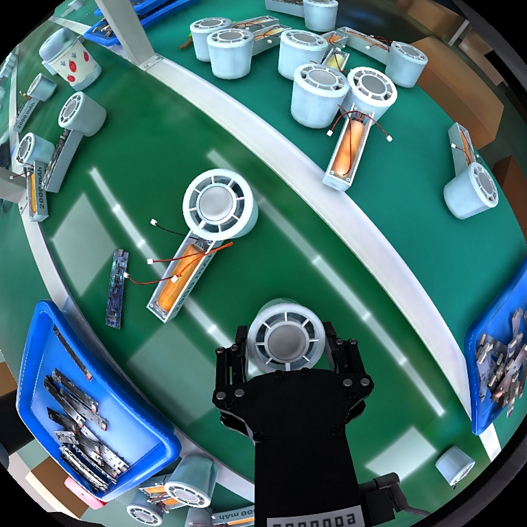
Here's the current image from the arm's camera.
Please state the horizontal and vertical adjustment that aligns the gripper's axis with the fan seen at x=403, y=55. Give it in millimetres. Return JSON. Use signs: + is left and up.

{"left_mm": -172, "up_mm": 314}

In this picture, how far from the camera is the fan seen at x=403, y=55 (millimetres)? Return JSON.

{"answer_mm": 171}

